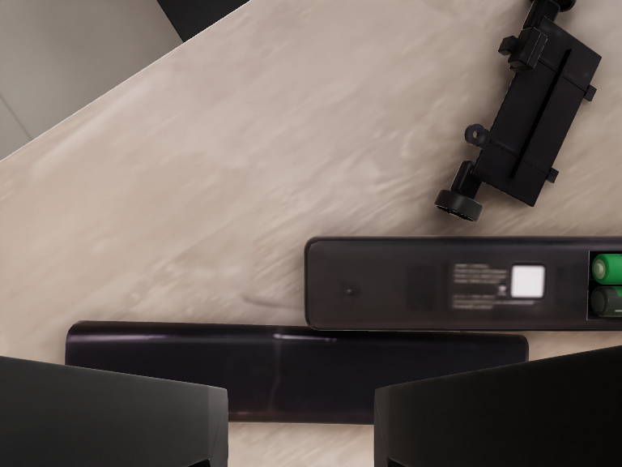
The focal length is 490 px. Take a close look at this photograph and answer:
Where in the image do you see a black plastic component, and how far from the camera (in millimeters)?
(546, 97), 171 millimeters

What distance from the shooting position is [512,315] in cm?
17.0

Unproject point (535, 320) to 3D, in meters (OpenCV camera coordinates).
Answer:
(0.078, 0.030, 0.170)

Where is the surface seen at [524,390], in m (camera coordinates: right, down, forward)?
(0.013, 0.010, 0.031)

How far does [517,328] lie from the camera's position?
0.170m

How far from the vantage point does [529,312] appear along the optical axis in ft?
0.557

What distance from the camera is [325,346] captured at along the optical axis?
17.8 centimetres

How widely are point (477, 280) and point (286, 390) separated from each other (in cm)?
7.8

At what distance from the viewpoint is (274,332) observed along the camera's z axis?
0.180 metres

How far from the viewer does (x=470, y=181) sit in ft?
0.561

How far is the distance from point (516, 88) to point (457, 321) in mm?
82

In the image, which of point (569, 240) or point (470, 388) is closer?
point (470, 388)

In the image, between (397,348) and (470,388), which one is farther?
(397,348)

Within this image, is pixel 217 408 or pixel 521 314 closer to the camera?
pixel 217 408

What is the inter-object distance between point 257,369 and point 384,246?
0.209 ft

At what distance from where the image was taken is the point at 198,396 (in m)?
0.065

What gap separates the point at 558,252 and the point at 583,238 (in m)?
0.010

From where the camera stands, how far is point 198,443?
6.5 centimetres
